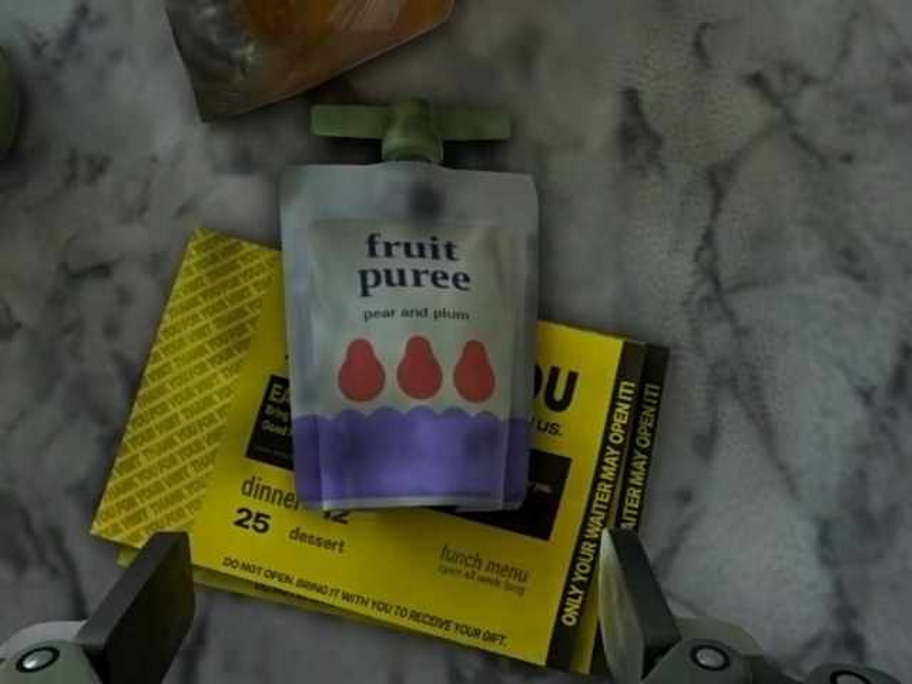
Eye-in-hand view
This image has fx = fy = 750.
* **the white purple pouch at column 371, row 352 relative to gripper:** Left by 12 millimetres / up by 27 millimetres / forward by 57 millimetres.
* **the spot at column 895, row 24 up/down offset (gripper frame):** Up by 125 millimetres.
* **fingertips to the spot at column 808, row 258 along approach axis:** 96 millimetres.
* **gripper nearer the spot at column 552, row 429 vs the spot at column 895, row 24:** The spot at column 552, row 429.
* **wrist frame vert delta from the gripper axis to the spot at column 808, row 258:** Up by 48 millimetres.
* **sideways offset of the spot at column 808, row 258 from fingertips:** Right by 130 millimetres.
